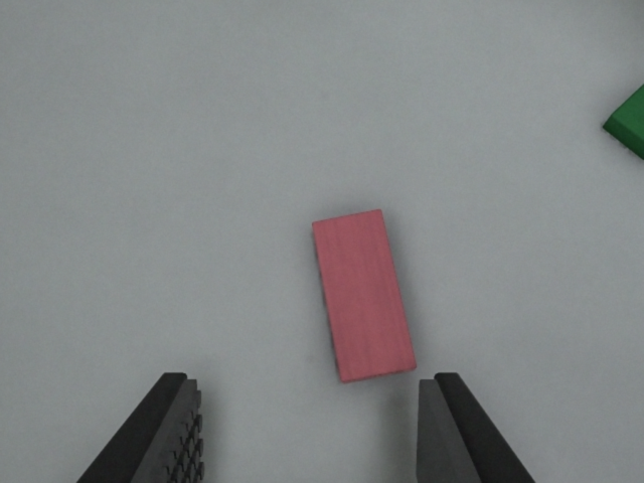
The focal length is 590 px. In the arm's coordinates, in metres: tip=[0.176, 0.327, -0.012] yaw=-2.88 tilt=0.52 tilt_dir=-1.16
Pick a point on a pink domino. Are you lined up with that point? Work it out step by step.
Pink domino: pixel (339, 247)
Going straight down, the gripper lands at: (326, 427)
Gap right in the picture ≈ 0.005 m
Gap up in the picture ≈ 0.045 m
Picture right, in the arm's axes = (cos(yaw), sin(yaw)) = (cos(-2.88), sin(-2.88)) = (-0.966, -0.259)
Picture up, in the arm's axes = (-sin(yaw), cos(yaw)) = (0.259, -0.966)
Move = gap right * picture right + gap up * picture up = 0.005 * (-0.966, -0.259) + 0.045 * (0.259, -0.966) = (0.007, -0.045) m
Target = tip + move = (0.176, 0.327) + (0.007, -0.045) = (0.183, 0.282) m
Distance to move = sqrt(0.007^2 + (-0.045)^2) = 0.046 m
Lined up (within 0.02 m)? 0.046 >= 0.02, so no
